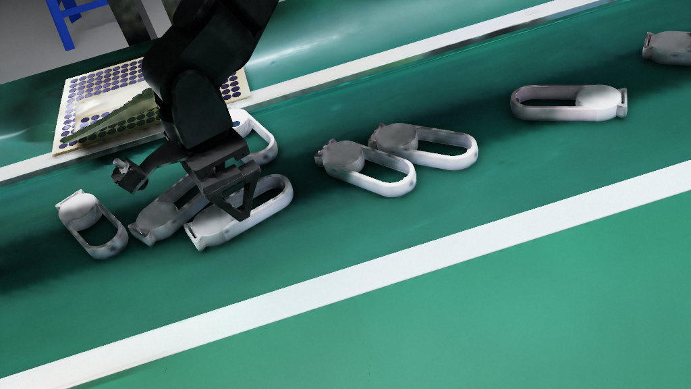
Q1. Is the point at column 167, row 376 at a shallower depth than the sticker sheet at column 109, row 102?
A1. Yes.

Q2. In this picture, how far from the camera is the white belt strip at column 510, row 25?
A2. 992 mm.

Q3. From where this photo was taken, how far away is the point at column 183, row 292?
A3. 735 mm.

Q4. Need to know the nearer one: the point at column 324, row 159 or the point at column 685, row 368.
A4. The point at column 685, row 368.

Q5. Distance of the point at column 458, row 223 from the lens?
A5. 727 mm.

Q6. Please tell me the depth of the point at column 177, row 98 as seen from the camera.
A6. 628 mm.

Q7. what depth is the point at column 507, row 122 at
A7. 839 mm.

